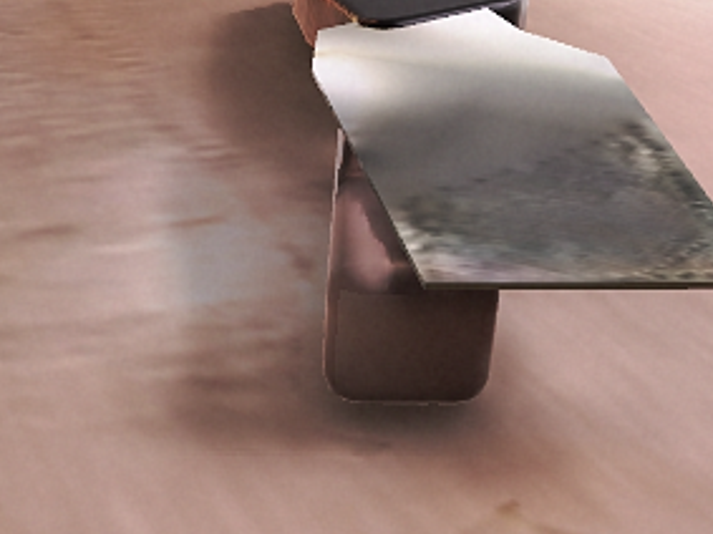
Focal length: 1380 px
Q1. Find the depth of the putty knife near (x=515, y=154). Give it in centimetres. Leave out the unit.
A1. 20.7

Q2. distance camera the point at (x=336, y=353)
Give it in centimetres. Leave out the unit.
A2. 17.9

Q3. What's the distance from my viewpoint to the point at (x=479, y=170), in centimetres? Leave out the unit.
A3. 20.2

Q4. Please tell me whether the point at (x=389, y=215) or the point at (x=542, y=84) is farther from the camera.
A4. point at (x=542, y=84)

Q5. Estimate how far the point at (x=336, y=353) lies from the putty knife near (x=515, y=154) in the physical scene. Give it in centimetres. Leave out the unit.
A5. 4.7

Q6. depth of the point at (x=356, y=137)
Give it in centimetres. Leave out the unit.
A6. 21.0

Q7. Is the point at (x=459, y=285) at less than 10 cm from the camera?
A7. No

